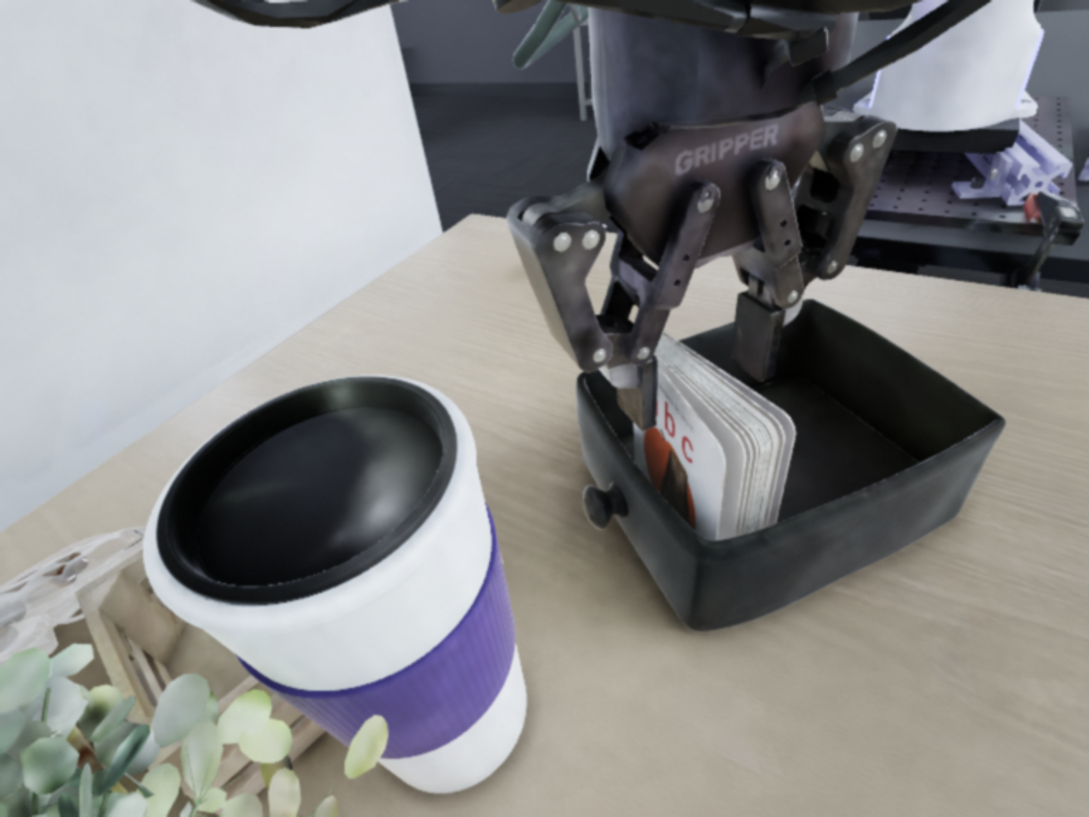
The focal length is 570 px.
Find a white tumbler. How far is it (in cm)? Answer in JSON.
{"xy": [453, 685], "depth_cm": 17.4}
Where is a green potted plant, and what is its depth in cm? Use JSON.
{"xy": [43, 705], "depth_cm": 12.9}
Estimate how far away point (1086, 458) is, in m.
0.320
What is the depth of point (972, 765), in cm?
22.2
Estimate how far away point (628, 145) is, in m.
0.169
